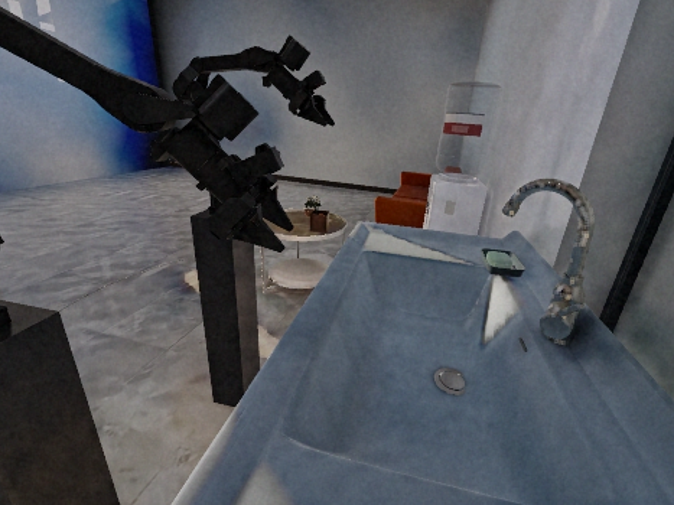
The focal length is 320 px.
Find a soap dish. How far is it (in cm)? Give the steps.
Pixel: (500, 270)
Endpoints: (483, 260), (525, 265)
Size in the image = √((525 - 483)² + (265 - 260)²) = 42 px
True size ≈ 10.2 cm
Distance = focal length × true size / size in the image = 320 × 10.2 / 42 = 77.7 cm
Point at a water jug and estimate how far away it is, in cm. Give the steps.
Pixel: (474, 143)
Endpoints: (443, 124), (491, 134)
Size in the image = √((491 - 443)² + (134 - 124)²) = 49 px
True size ≈ 24.9 cm
Distance = focal length × true size / size in the image = 320 × 24.9 / 49 = 162.6 cm
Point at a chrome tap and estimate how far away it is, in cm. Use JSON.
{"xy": [569, 296], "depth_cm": 52.5}
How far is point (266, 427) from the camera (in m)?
0.363
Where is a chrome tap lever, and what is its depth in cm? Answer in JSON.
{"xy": [562, 322], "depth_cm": 49.1}
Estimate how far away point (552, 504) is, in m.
0.377
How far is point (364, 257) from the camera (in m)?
0.868
